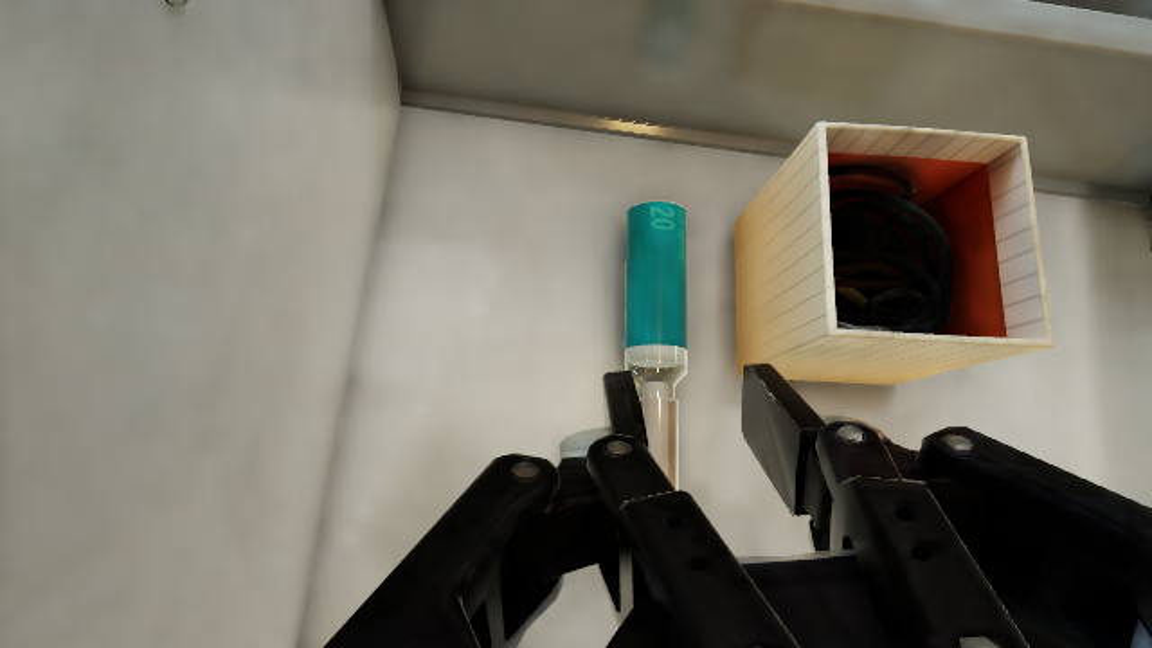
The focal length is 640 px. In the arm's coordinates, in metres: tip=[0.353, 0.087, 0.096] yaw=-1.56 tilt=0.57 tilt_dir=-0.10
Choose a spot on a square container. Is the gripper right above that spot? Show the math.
Square container: pixel (1010, 296)
Where the gripper would land: (646, 416)
Gap right in the picture: about 0.102 m
Gap up in the picture: about 0.026 m
Picture right, in the arm's axes = (cos(yaw), sin(yaw)) = (cos(-1.56), sin(-1.56)) = (0.011, -1.000)
Picture up, in the arm's axes = (-sin(yaw), cos(yaw)) = (1.000, 0.011)
Move = gap right * picture right + gap up * picture up = 0.102 * (0.011, -1.000) + 0.026 * (1.000, 0.011) = (0.027, -0.102) m
New position = tip + move = (0.353, 0.087) + (0.027, -0.102) = (0.380, -0.015) m
Distance to move = sqrt(0.027^2 + (-0.102)^2) = 0.106 m
Lined up (within 0.02 m)? 0.106 >= 0.02, so no
